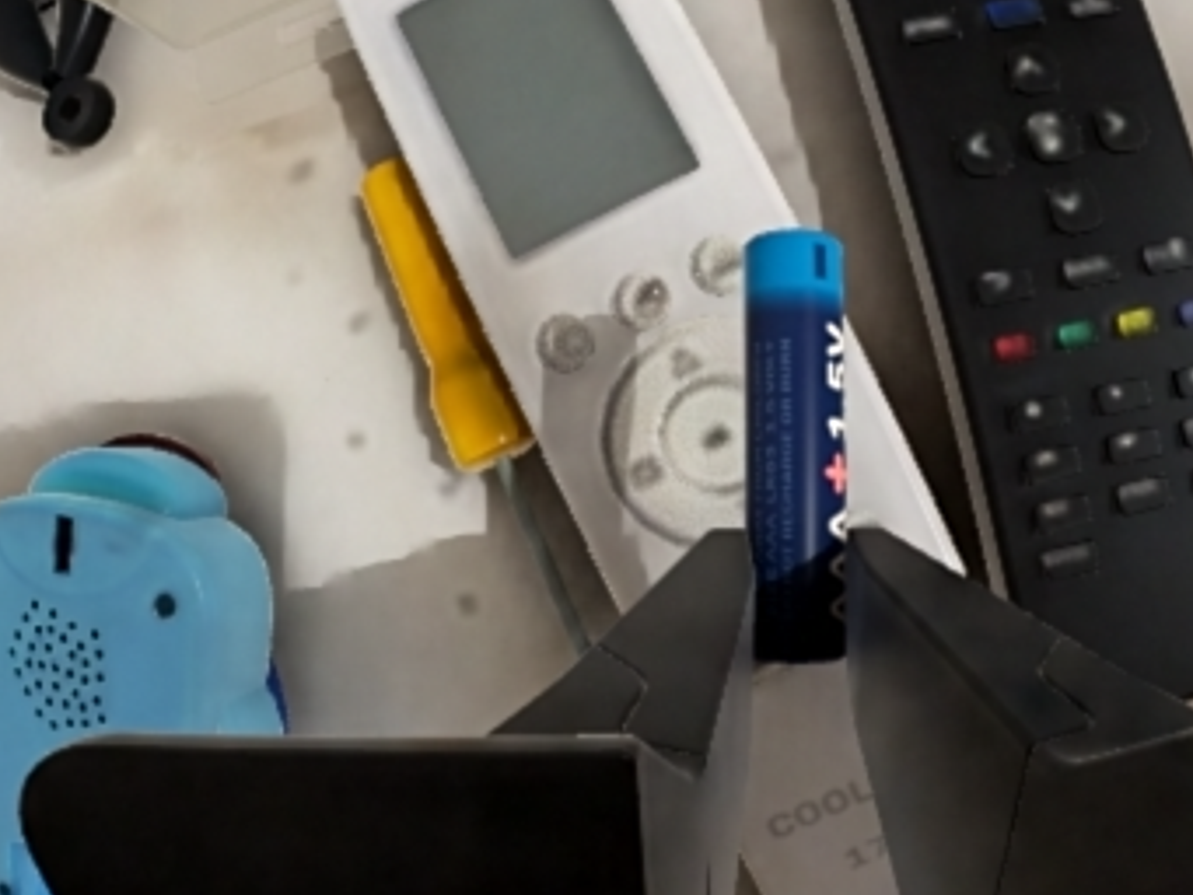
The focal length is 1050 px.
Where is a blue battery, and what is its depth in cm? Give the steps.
Position in the image: (802, 519)
Edges: (794, 227), (794, 664)
Size in the image = 664 - 227 = 437 px
Real size ~ 4.6 cm
Distance from the camera = focal length * real size / size in the image = 1050 * 4.6 / 437 = 11.1 cm
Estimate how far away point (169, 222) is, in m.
0.18
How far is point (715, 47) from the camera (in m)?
0.17
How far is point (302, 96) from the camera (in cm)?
17.1
